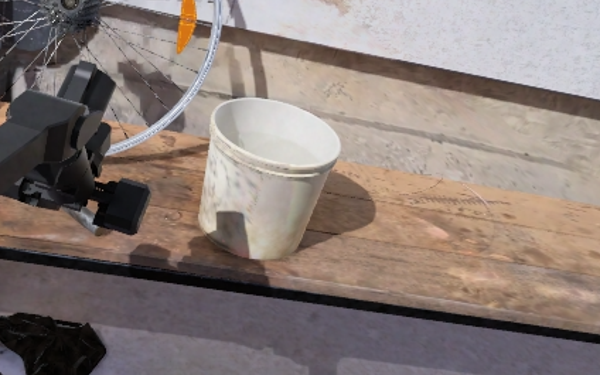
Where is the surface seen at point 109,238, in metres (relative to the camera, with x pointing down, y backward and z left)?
(0.084, -1.225, 0.313)

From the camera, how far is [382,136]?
1762 millimetres

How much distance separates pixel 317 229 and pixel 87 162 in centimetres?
64.9

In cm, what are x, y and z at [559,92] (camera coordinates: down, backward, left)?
(-21.3, -170.1, -57.6)

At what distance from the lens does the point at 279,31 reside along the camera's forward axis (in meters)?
1.548

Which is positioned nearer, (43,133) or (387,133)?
(43,133)

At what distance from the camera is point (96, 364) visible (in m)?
1.501

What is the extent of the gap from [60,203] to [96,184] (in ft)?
0.173

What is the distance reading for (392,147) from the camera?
1781 millimetres

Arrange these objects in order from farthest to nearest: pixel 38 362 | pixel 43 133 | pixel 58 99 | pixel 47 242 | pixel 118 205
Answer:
pixel 38 362
pixel 47 242
pixel 118 205
pixel 58 99
pixel 43 133

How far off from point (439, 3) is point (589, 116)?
50.7cm

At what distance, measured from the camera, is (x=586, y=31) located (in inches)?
64.15

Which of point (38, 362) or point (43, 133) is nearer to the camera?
point (43, 133)

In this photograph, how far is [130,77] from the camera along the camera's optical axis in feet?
5.261

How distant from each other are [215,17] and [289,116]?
0.811 ft

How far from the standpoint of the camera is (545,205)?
5.693 ft

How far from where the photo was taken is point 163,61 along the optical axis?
1.594 metres
